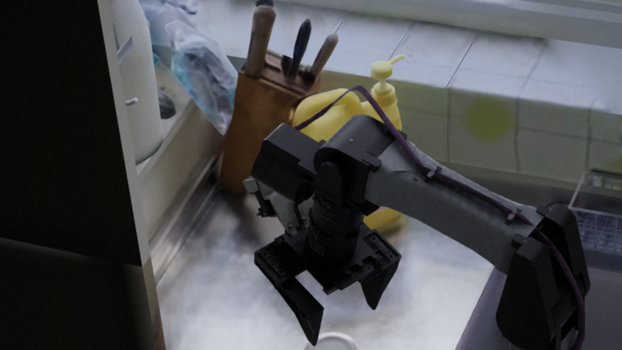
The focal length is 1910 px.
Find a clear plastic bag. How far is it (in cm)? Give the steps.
Position in the image: (189, 51)
Endpoints: (169, 22), (233, 110)
Size in pixels = √((233 − 169)² + (110 − 22)²) = 109 px
Real size ≈ 15.8 cm
Distance = focal length × real size / size in pixels = 1910 × 15.8 / 109 = 276.9 cm
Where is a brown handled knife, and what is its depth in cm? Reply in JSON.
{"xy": [321, 58], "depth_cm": 260.6}
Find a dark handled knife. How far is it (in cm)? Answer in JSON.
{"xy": [300, 42], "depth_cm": 259.3}
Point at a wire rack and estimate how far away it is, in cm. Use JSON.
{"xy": [597, 235], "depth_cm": 265.1}
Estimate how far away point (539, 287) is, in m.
1.910
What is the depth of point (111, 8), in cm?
246.2
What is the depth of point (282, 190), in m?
2.072
